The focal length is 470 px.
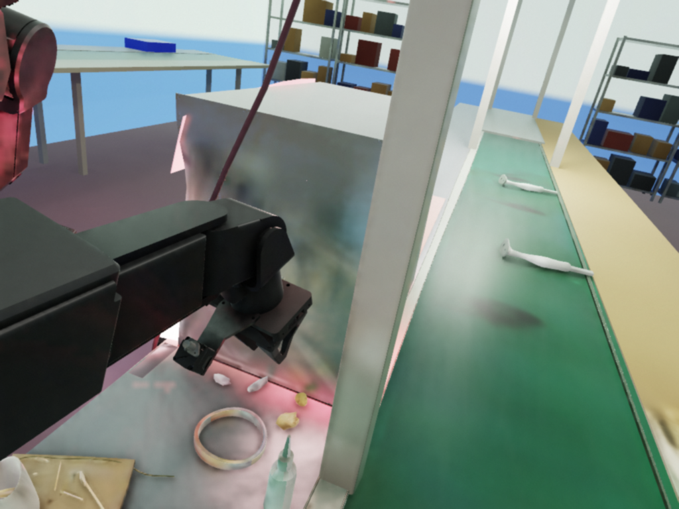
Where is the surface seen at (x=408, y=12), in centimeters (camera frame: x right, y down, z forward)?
(4.9, -17.0, 32.9)

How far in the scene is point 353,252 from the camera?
55.5cm

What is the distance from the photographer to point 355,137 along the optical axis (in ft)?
1.661

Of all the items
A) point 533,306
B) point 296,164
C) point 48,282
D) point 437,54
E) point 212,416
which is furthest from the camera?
point 533,306

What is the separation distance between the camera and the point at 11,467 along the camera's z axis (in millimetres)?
446

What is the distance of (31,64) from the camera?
0.680m

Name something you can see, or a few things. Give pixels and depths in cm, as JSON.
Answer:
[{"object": "round ring", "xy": [247, 462], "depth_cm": 53.5}, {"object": "bottle", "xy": [285, 481], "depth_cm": 46.2}]

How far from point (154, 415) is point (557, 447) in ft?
1.782

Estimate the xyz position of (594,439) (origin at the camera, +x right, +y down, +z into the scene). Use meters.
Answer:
(0.368, 0.267, 0.676)

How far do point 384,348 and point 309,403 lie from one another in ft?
0.815

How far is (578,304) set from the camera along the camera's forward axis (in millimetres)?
1064

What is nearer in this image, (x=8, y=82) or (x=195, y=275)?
(x=195, y=275)

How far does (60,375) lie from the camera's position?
23.5cm

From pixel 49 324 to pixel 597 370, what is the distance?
0.879 metres

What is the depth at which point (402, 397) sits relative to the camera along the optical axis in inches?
27.21

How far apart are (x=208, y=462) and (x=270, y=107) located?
425mm

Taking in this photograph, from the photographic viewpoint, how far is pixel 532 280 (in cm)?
114.6

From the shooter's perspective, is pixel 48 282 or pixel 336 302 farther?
pixel 336 302
